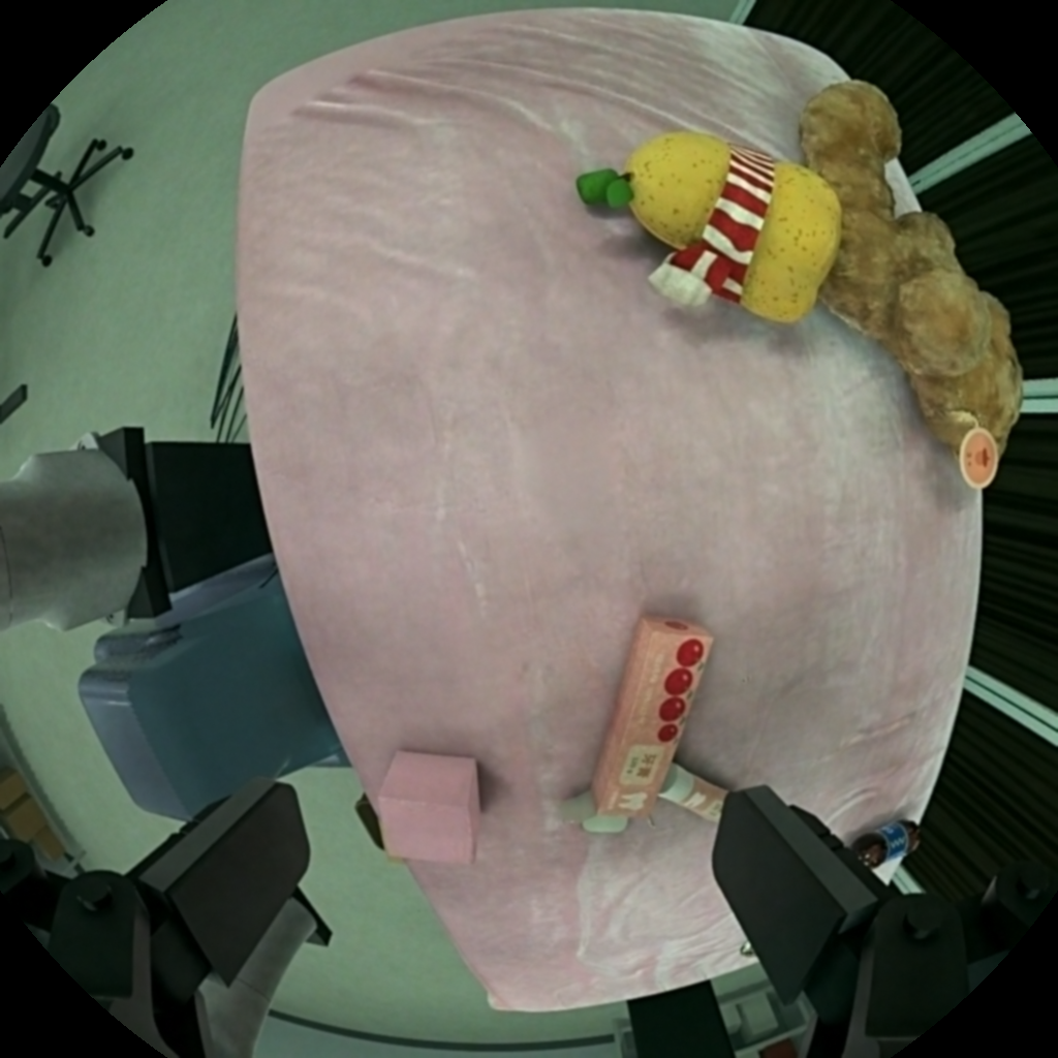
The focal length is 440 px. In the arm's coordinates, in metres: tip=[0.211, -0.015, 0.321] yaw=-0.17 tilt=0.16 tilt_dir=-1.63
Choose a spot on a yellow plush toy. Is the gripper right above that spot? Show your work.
Yellow plush toy: pixel (773, 267)
Going straight down, the gripper lands at: (517, 556)
Gap right in the picture ≈ 0.154 m
Gap up in the picture ≈ 0.191 m
Picture right, in the arm's axes = (cos(yaw), sin(yaw)) = (cos(-0.17), sin(-0.17)) = (0.986, -0.169)
Picture up, in the arm's axes = (-sin(yaw), cos(yaw)) = (0.169, 0.986)
Move = gap right × picture right + gap up × picture up = 0.154 × (0.986, -0.169) + 0.191 × (0.169, 0.986) = (0.184, 0.162) m
Target = tip + move = (0.211, -0.015) + (0.184, 0.162) = (0.395, 0.147) m
Distance to move = √(0.184² + 0.162²) = 0.245 m
Lined up (within 0.02 m)? 0.245 ≥ 0.02, so no
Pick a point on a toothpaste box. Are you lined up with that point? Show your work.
Toothpaste box: pixel (664, 663)
Going straight down, the gripper lands at: (517, 556)
Gap right in the picture ≈ 0.101 m
Gap up in the picture ≈ -0.069 m
Picture right, in the arm's axes = (cos(yaw), sin(yaw)) = (cos(-0.17), sin(-0.17)) = (0.986, -0.169)
Picture up, in the arm's axes = (-sin(yaw), cos(yaw)) = (0.169, 0.986)
Move = gap right × picture right + gap up × picture up = 0.101 × (0.986, -0.169) + (-0.069) × (0.169, 0.986) = (0.088, -0.085) m
Target = tip + move = (0.211, -0.015) + (0.088, -0.085) = (0.299, -0.100) m
Distance to move = √(0.088² + (-0.085)²) = 0.122 m
Lined up (within 0.02 m)? 0.122 ≥ 0.02, so no
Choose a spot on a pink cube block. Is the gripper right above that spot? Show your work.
Pink cube block: pixel (429, 830)
Going straight down, the gripper lands at: (517, 556)
Gap right in the picture ≈ -0.069 m
Gap up in the picture ≈ -0.203 m
Picture right, in the arm's axes = (cos(yaw), sin(yaw)) = (cos(-0.17), sin(-0.17)) = (0.986, -0.169)
Picture up, in the arm's axes = (-sin(yaw), cos(yaw)) = (0.169, 0.986)
Move = gap right × picture right + gap up × picture up = -0.069 × (0.986, -0.169) + (-0.203) × (0.169, 0.986) = (-0.102, -0.188) m
Target = tip + move = (0.211, -0.015) + (-0.102, -0.188) = (0.109, -0.203) m
Distance to move = √((-0.102)² + (-0.188)²) = 0.214 m
Lined up (within 0.02 m)? 0.214 ≥ 0.02, so no
